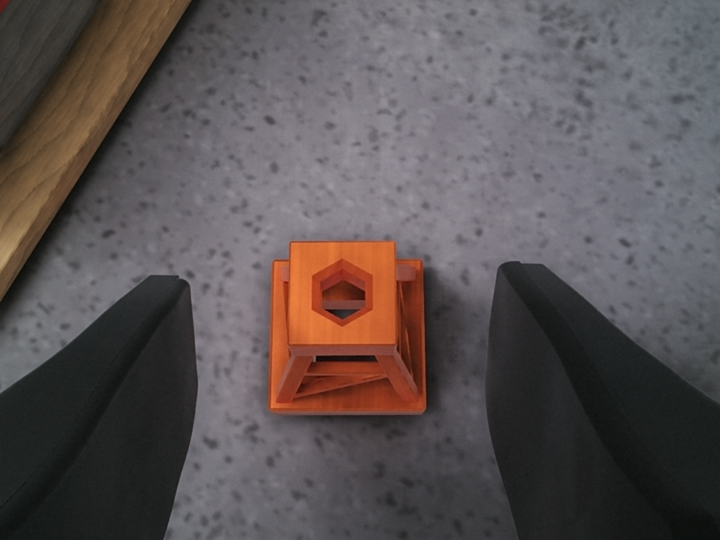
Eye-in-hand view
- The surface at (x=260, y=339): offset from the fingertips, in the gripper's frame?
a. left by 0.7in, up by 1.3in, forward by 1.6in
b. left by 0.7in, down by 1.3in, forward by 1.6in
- b. left by 0.7in, down by 1.3in, forward by 1.6in
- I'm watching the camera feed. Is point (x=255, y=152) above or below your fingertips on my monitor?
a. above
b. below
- a. above
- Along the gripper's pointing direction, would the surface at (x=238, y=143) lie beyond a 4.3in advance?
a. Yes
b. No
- b. No
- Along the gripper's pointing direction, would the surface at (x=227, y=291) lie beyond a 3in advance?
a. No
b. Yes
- a. No
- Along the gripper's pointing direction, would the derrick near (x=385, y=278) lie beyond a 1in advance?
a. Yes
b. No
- b. No
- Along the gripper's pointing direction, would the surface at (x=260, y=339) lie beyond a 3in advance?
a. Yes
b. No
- b. No
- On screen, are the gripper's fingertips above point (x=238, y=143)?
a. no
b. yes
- a. no
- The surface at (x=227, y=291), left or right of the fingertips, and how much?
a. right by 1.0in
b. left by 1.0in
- b. left by 1.0in
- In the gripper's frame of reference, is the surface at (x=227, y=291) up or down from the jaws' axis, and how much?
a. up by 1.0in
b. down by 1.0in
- b. down by 1.0in
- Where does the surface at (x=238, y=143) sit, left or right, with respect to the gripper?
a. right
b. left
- b. left
